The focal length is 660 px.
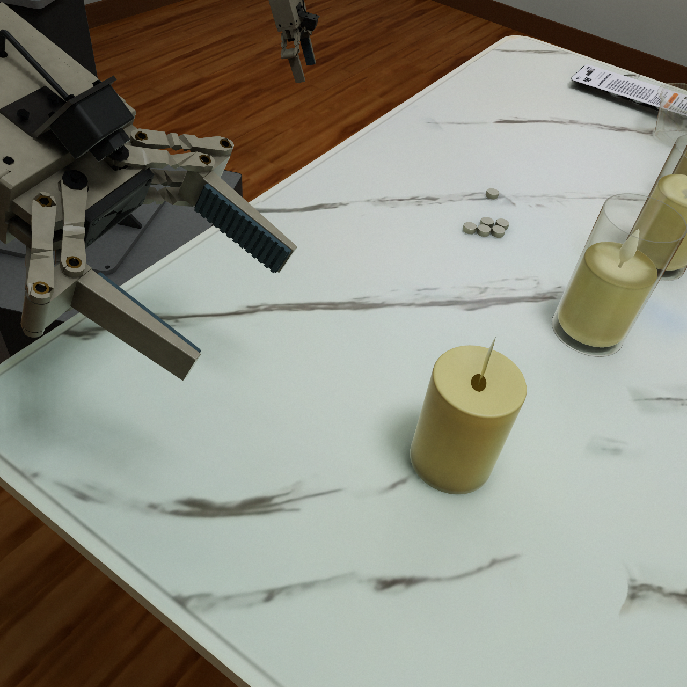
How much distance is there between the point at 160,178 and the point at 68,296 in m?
0.100

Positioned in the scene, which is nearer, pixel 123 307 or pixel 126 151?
pixel 123 307

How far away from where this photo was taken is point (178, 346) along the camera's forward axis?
280 millimetres

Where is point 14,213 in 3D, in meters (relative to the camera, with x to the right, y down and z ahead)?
(-0.140, -0.055, 0.282)

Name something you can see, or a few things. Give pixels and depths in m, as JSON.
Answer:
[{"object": "white battery card pack", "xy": [616, 82], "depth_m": 0.760}, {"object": "yellow led candle", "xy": [458, 386], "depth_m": 0.339}, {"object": "cream led candle", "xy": [614, 247], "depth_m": 0.405}]

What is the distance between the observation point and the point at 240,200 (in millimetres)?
337

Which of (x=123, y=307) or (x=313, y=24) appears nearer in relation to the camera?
(x=123, y=307)

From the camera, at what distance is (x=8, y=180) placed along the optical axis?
27.0 centimetres

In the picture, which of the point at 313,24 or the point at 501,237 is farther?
the point at 313,24

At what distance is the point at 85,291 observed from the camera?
27.6 centimetres

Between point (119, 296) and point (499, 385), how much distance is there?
0.626 feet

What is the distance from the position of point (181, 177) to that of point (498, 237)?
29.0cm

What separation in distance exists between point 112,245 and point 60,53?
0.877 m

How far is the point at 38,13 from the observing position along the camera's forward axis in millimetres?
884

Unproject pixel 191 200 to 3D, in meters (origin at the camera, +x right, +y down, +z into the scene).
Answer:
(-0.079, -0.075, 0.346)

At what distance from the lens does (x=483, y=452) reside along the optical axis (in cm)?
34.7

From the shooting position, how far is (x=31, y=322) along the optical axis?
270mm

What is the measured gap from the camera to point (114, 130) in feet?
0.907
